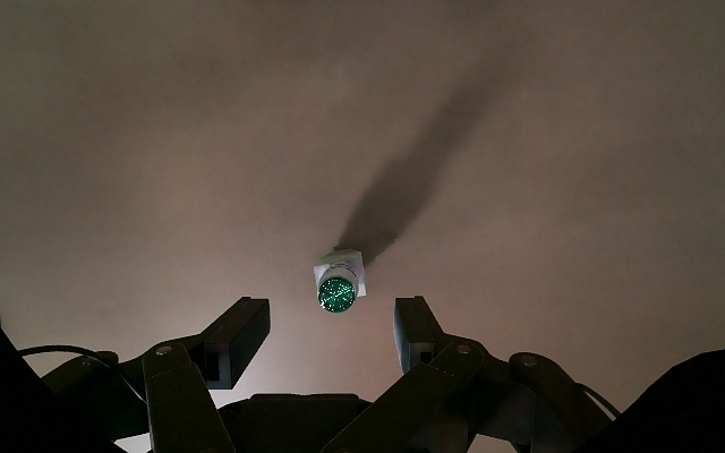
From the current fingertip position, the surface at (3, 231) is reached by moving 31.4 cm to the left, 3.1 cm up and 9.8 cm forward.
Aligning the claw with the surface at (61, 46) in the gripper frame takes 24.2 cm to the left and 19.1 cm up.
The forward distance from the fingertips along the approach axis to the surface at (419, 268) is 9.8 cm.
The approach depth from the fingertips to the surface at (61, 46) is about 9.9 cm.
